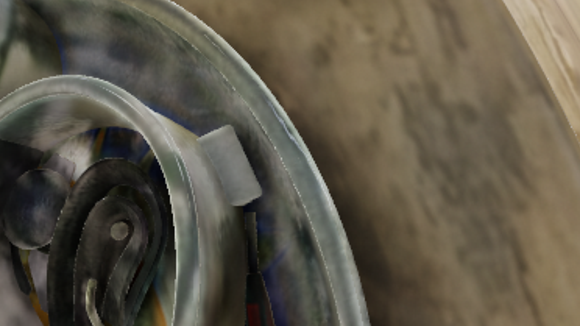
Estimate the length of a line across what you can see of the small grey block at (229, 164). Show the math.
Physical size ≈ 2.1 cm
Edge pixels: (213, 131), (249, 202)
Size in the image = √((249 - 213)² + (202 - 131)²) = 80 px
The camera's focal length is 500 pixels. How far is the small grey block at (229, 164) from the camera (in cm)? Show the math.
Depth = focal length · physical size / size in the image = 500 · 2.1 / 80 = 13.1 cm
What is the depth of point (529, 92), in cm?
14.2
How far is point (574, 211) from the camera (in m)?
0.137
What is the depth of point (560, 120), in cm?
13.9
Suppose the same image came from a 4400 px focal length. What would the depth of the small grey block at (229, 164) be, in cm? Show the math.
Depth = focal length · physical size / size in the image = 4400 · 2.1 / 80 = 115.5 cm
